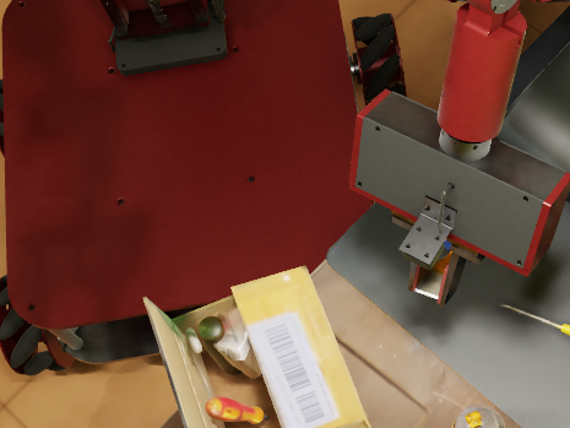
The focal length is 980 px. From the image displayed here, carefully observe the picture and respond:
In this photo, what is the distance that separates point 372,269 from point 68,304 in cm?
60.8

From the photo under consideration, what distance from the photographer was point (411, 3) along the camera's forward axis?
1952mm

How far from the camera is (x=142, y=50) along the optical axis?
5.165ft

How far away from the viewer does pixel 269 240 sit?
4.665 feet

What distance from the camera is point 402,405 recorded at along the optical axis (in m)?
0.92

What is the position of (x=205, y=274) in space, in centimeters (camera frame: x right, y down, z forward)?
(-11.2, 8.6, 141.7)

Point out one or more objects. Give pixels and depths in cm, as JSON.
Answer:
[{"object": "brown cardboard box", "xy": [313, 389], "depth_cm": 82.1}]

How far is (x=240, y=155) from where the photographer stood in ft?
4.88

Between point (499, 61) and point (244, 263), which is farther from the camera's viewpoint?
point (244, 263)

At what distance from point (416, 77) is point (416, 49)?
63 millimetres

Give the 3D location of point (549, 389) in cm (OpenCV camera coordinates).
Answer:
(24.9, 16.5, 89.4)

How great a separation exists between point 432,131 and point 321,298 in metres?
0.30

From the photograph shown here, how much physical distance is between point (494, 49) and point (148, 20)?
39.32 inches

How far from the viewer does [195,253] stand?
1.43m

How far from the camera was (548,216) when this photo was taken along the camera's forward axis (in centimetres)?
67.3

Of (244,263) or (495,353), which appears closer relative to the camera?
(495,353)

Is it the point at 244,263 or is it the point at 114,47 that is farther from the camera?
the point at 114,47

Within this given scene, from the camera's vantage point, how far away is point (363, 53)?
1.77 meters
